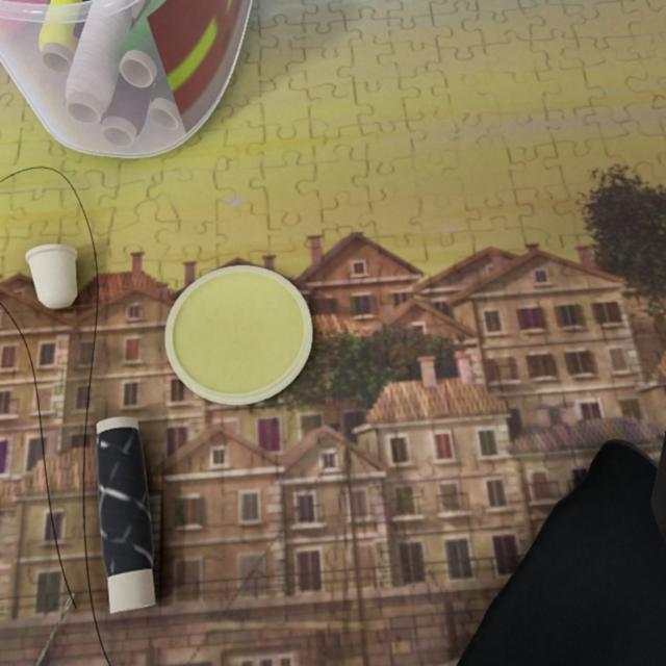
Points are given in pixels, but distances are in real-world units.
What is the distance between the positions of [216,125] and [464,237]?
0.333ft

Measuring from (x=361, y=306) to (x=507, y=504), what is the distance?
0.250 ft

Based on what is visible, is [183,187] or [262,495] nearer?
[262,495]

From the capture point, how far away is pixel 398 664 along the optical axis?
6.85 inches

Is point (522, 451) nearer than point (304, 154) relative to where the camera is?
Yes

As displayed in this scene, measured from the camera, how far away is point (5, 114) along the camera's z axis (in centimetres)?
24.5

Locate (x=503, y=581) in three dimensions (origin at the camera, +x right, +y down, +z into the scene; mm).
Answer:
(48, 70, 181)

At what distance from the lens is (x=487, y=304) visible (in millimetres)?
213

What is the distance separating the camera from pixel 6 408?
0.663ft

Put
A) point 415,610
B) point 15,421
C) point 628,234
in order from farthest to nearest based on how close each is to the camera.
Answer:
point 628,234 > point 15,421 > point 415,610

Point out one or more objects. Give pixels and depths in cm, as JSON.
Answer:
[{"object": "pale yellow disc", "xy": [221, 340], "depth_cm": 20.5}, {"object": "black thread spool", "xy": [121, 462], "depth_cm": 18.2}, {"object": "white thimble", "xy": [54, 261], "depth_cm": 20.6}]

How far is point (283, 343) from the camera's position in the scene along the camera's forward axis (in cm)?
20.4

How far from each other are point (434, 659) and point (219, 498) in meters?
0.075

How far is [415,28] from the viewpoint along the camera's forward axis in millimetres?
258

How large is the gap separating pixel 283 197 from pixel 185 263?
4.2 centimetres

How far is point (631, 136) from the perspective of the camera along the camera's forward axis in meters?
0.237

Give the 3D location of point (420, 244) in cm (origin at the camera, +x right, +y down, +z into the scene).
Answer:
(3.0, -3.1, 22.1)

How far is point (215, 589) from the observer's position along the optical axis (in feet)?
0.596
